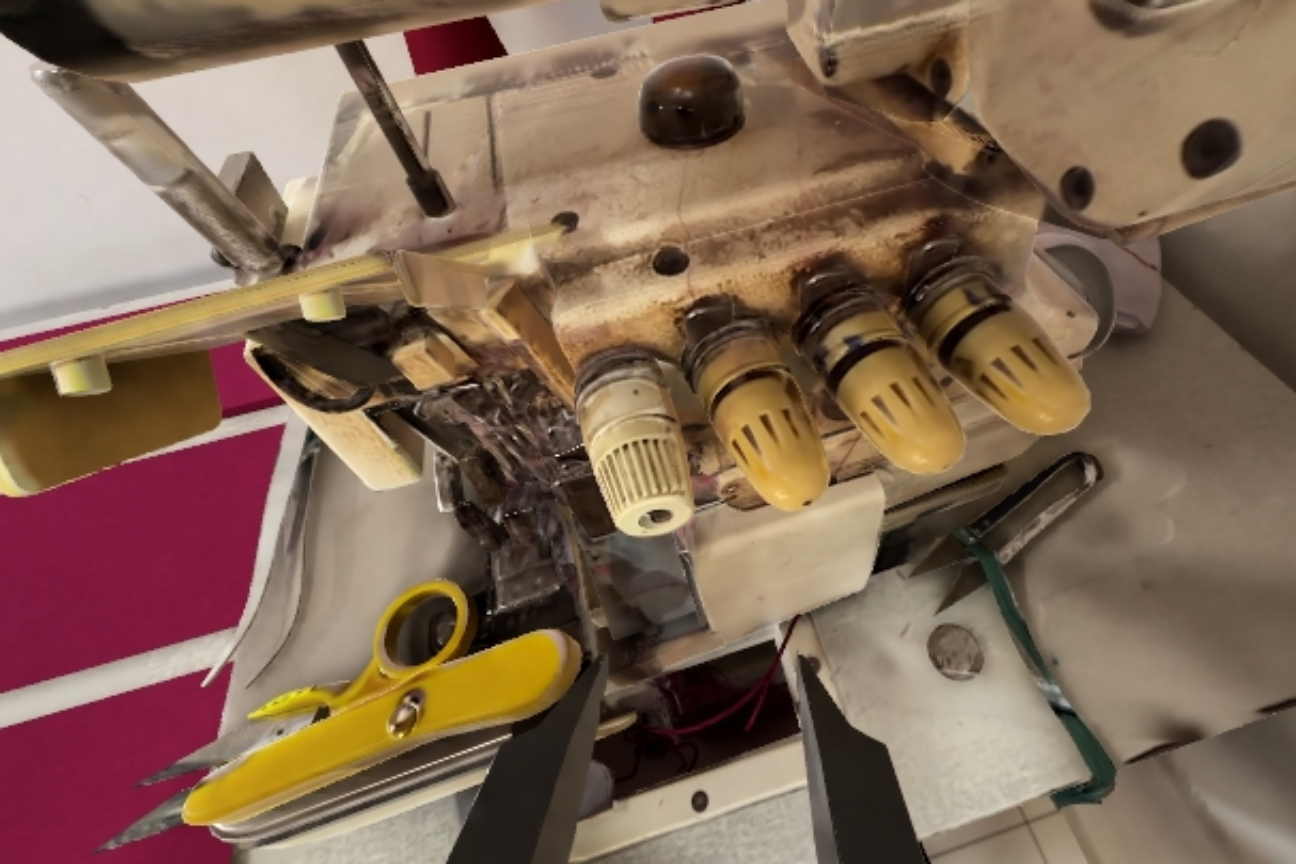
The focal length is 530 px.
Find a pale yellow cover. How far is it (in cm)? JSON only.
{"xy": [146, 400], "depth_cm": 8.3}
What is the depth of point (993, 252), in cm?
12.8
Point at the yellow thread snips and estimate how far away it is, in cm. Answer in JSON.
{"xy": [515, 670], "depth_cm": 14.0}
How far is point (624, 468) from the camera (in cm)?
10.0
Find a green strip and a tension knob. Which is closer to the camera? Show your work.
Green strip: pixel (1032, 660), depth: about 21.9 cm
Tension knob: pixel (626, 464), depth: about 10.0 cm
Depths: 10.0 < 21.9
Closer: tension knob
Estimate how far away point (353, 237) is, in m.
0.117
